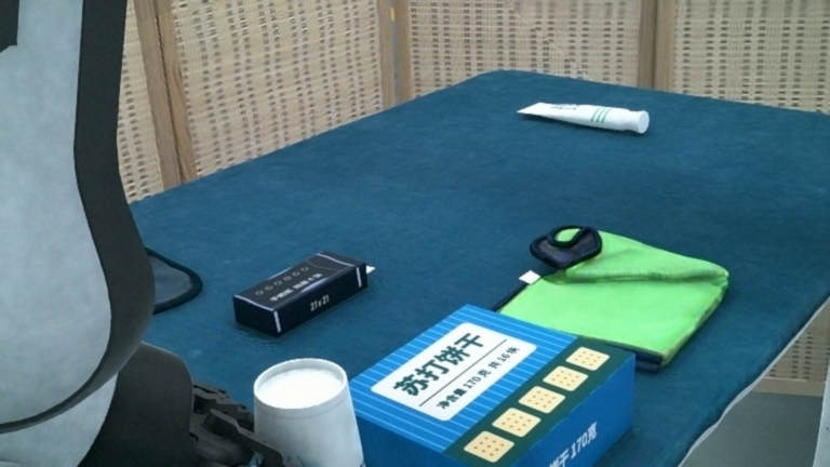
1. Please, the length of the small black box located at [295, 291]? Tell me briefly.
Best guess, 12 cm.
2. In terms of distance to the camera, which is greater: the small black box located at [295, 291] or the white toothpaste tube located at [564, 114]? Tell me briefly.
Farther: the white toothpaste tube
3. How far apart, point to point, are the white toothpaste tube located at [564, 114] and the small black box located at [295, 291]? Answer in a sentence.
I get 60 cm.
